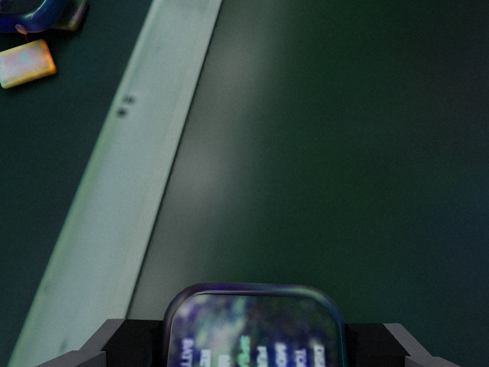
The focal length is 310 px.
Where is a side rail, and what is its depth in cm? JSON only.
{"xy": [91, 253], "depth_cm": 14.7}
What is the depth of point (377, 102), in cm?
17.8
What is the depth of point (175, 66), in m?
0.181
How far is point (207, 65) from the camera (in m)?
0.186
